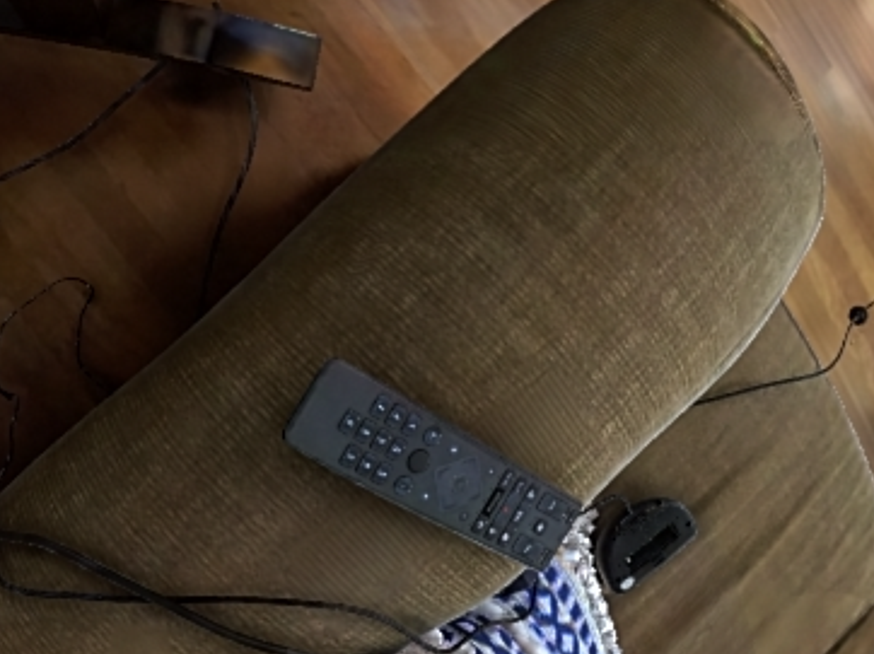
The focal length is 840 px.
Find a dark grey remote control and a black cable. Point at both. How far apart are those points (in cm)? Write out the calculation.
Dark grey remote control: pixel (341, 428), depth ≈ 36.8 cm
Black cable: pixel (126, 582), depth ≈ 37.3 cm
Gap in the image plane ≈ 13.2 cm
Depth gap = 37.3 − 36.8 = 0.5 cm
Total distance = √(gap in the image plane² + depth gap²) = √(13.2² + 0.5²) = 13.2 cm
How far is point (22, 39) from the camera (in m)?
1.042
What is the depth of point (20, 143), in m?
1.044
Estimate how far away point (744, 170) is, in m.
0.449
